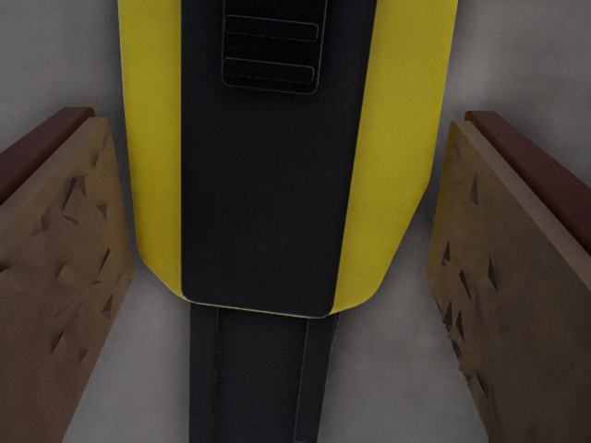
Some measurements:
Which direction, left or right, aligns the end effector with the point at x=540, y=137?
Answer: Right.
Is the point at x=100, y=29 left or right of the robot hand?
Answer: Left.
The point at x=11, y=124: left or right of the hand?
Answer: From what I can see, left.
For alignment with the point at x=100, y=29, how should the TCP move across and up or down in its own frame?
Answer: Go 2.4 cm to the left and 1.8 cm up.
